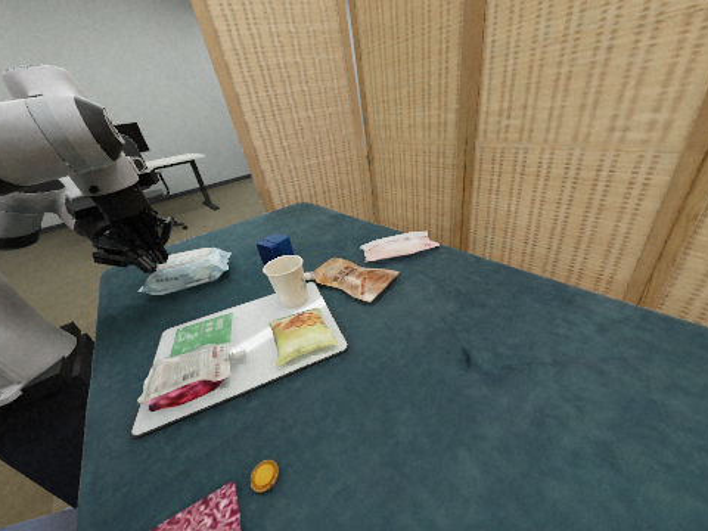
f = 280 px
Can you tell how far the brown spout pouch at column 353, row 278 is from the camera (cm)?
About 57.9 cm from the camera.
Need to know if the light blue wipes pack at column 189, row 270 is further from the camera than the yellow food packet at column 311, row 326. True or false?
true
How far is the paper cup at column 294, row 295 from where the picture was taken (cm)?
Roughly 52.7 cm from the viewpoint.
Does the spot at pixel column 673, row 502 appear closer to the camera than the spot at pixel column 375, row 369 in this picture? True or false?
true
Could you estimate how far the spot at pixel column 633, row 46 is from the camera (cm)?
Estimated at 51.7 cm.
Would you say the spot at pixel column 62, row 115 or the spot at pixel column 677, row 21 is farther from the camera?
The spot at pixel column 677, row 21 is further away.
